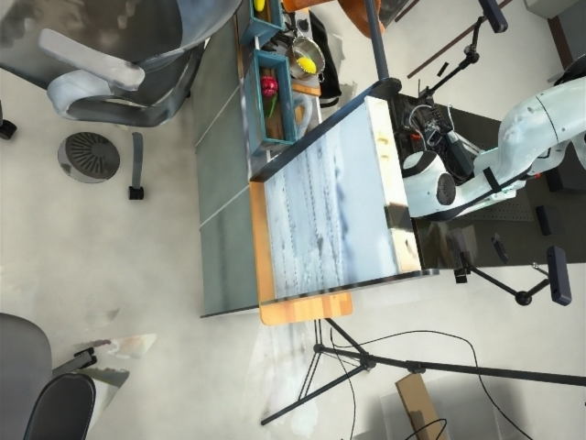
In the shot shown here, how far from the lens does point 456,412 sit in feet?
6.62

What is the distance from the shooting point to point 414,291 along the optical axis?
209.3cm

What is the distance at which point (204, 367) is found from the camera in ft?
4.75

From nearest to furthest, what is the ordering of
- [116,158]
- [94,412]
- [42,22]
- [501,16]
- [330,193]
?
[330,193]
[42,22]
[501,16]
[94,412]
[116,158]

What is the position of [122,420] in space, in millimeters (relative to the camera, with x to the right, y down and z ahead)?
(-559, 655, 1273)

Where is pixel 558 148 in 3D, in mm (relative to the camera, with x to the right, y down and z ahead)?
(784, -212, 1146)

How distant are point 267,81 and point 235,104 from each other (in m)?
0.27

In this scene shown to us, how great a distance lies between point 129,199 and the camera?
1.44 metres

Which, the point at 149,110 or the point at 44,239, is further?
the point at 44,239

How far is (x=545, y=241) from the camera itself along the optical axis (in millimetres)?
1541

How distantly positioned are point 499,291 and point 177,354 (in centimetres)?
203.0

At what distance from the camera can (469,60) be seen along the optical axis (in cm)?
121.8

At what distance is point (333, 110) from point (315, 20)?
1.516ft

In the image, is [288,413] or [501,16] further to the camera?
[288,413]

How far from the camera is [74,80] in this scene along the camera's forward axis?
2.966 ft

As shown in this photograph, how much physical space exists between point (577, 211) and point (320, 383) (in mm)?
1378

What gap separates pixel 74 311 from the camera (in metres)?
1.29

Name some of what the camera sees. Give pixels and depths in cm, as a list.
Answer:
- light stand (560, 379): 82.1 cm
- red toy (271, 84): 100.6 cm
- silver pot (301, 49): 126.2 cm
